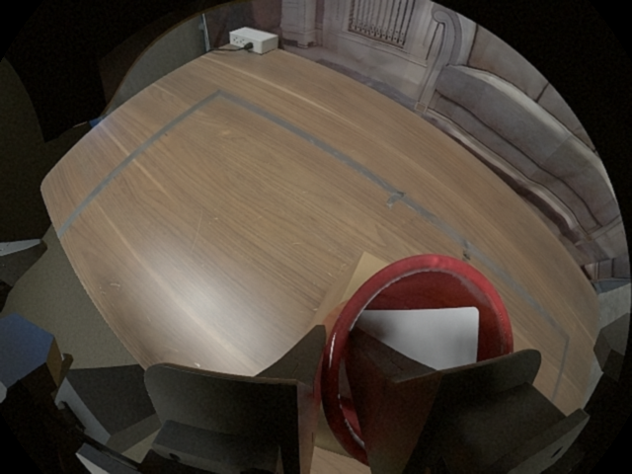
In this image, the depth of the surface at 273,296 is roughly 32.1 centimeters.
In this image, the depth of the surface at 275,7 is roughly 46.7 centimeters.
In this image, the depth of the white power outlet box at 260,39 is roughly 51.5 centimeters.
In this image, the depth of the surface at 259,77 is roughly 50.7 centimeters.
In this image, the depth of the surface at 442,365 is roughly 9.7 centimeters.
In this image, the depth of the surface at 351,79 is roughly 55.0 centimeters.
